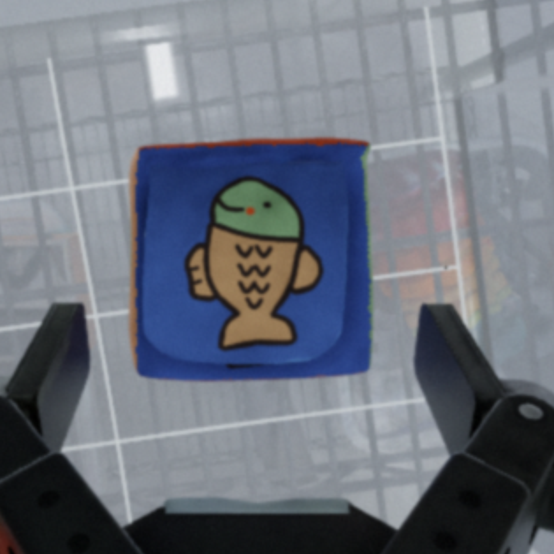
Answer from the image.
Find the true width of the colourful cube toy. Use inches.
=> 3.1 inches wide.
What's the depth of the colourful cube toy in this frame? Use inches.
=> The colourful cube toy sits about 7.2 inches away.
